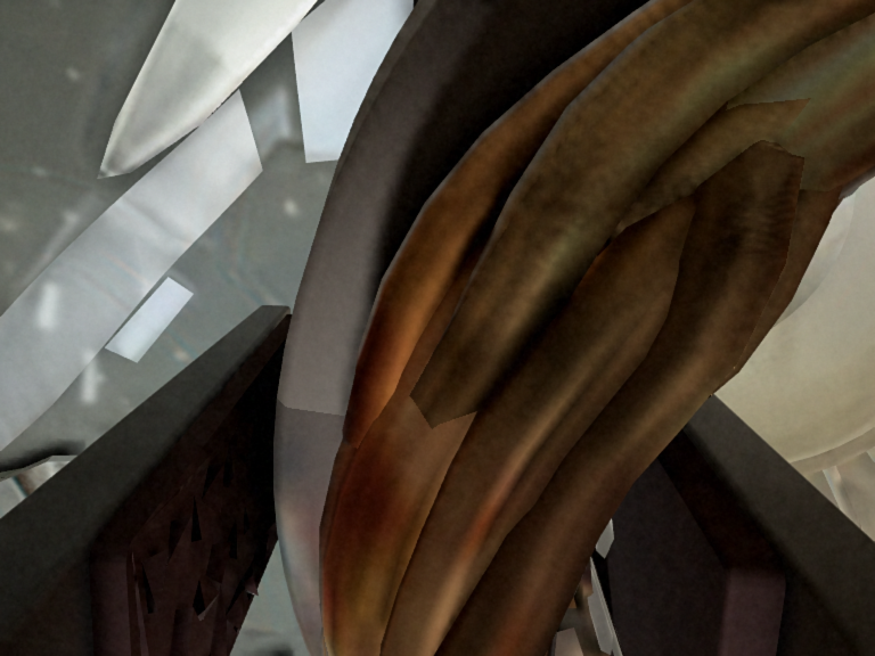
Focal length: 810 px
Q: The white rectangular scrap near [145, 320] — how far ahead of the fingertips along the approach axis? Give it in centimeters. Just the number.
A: 13.4
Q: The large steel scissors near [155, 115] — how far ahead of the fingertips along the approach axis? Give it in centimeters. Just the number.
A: 11.9
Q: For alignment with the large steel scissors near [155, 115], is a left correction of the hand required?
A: yes
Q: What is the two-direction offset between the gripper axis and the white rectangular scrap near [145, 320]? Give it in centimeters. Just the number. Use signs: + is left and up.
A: [8.7, -2.4]
